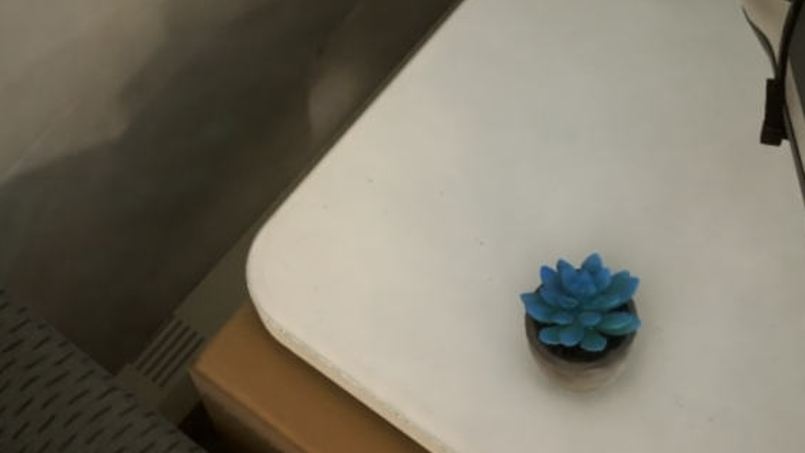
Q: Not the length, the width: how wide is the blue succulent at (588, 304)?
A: 6.1 cm.
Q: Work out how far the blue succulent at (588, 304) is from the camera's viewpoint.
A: 108.5 cm.
